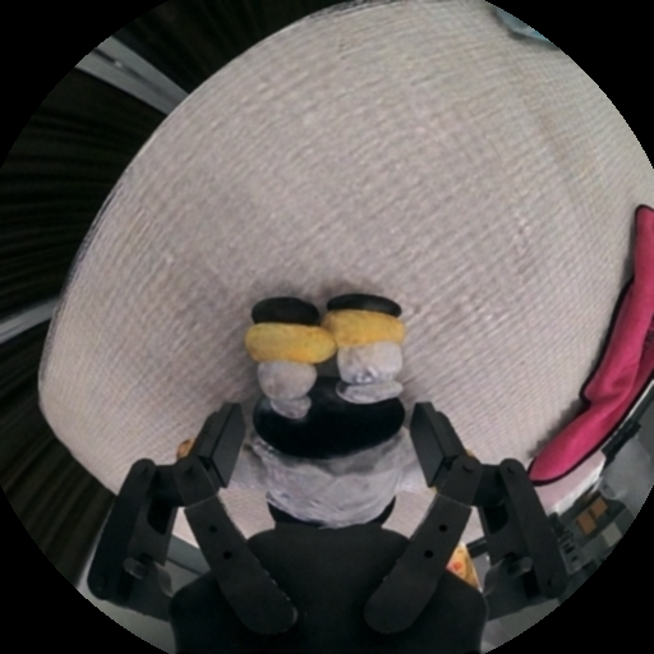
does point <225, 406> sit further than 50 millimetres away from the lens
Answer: Yes
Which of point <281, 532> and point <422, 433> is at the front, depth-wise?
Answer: Point <281, 532>, it seems.
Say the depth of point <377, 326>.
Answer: Approximately 101 millimetres.
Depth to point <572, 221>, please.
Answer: Somewhere near 109 millimetres.
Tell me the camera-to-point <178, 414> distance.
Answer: Point <178, 414> sits about 166 millimetres away.
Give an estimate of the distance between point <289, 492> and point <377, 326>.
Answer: It comes to 90 millimetres.
